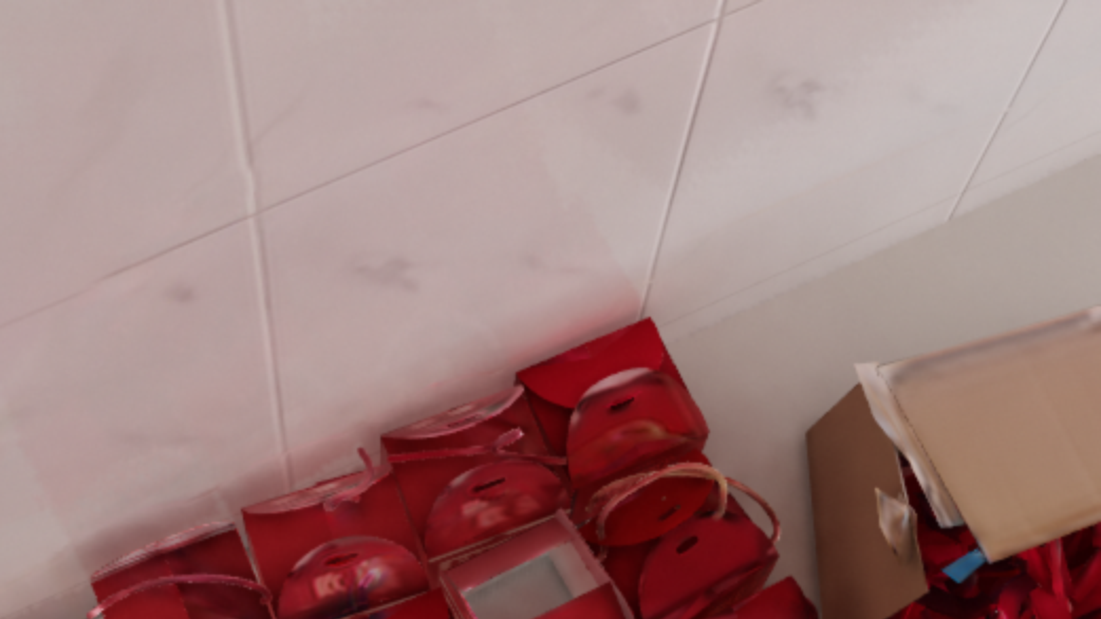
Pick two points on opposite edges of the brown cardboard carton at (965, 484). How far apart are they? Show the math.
True span ≈ 13.3 cm
Edges: (933, 351), (984, 561)
Apparent span = sqrt((984 - 933)^2 + (561 - 351)^2) = 216 px
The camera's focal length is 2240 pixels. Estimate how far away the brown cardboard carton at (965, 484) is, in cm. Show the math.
Distance = focal length * true span / apparent span = 2240 * 13.3 / 216 = 137.9 cm
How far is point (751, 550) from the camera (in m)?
1.407
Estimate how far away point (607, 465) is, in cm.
142.9
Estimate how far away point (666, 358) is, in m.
1.457
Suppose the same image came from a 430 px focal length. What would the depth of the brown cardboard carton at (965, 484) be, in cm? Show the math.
Distance = focal length * true span / apparent span = 430 * 13.3 / 216 = 26.5 cm
